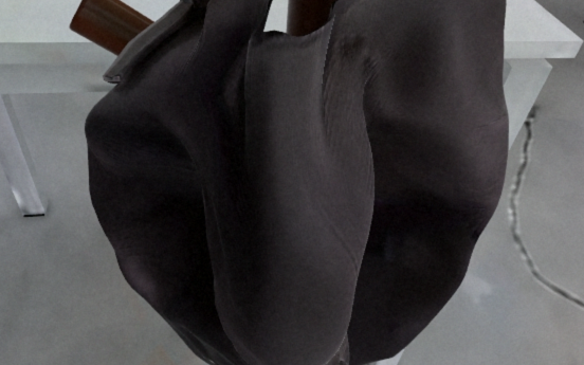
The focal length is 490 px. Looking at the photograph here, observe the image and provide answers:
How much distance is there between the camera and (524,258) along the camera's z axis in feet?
4.092

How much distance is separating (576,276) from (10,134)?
135.9cm

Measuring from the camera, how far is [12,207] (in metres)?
1.233

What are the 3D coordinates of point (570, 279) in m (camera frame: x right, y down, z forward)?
(0.697, 0.243, 1.209)

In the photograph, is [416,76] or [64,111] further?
[64,111]

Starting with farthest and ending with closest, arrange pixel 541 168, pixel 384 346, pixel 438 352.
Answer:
pixel 541 168 > pixel 438 352 > pixel 384 346

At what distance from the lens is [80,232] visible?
1195 millimetres

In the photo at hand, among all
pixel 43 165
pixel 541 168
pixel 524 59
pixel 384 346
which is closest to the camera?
pixel 384 346

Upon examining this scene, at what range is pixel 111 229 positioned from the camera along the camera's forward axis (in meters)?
0.167

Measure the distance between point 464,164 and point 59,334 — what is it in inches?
41.29

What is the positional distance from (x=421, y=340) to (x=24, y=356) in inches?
31.69

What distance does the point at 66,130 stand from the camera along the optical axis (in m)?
1.466

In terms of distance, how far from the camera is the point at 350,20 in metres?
0.119

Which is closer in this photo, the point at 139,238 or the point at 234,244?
the point at 234,244

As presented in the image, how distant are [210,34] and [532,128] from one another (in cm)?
178.5

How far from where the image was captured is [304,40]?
9.7 cm

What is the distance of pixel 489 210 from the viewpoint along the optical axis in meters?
0.166

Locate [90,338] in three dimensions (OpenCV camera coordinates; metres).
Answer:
(-0.408, 0.315, 1.000)

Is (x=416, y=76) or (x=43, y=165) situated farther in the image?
(x=43, y=165)

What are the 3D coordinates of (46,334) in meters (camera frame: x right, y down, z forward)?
(-0.495, 0.307, 0.997)

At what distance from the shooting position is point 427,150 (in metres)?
0.145

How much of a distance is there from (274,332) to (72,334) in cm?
101.8

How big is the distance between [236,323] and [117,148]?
0.061 m
